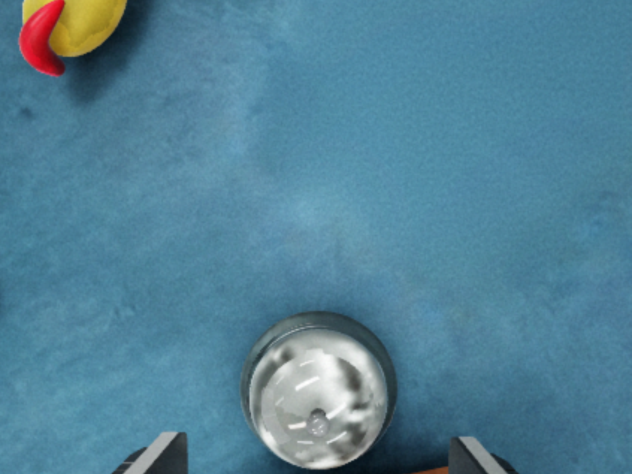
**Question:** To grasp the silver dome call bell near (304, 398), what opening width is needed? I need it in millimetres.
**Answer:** 79 millimetres

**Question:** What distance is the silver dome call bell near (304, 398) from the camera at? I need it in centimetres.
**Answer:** 18.0 centimetres

